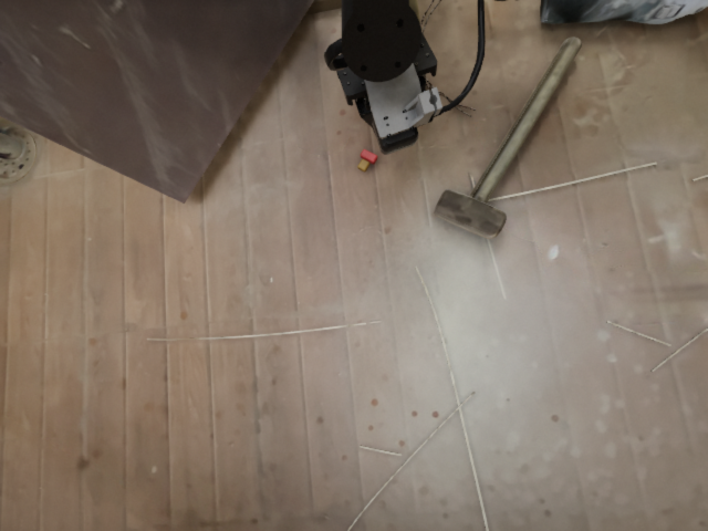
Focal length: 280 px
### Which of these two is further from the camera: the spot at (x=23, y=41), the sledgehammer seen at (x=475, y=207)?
The sledgehammer seen at (x=475, y=207)

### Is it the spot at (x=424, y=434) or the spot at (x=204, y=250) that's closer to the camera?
The spot at (x=424, y=434)

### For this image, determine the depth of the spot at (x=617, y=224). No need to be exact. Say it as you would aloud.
Forty-three centimetres

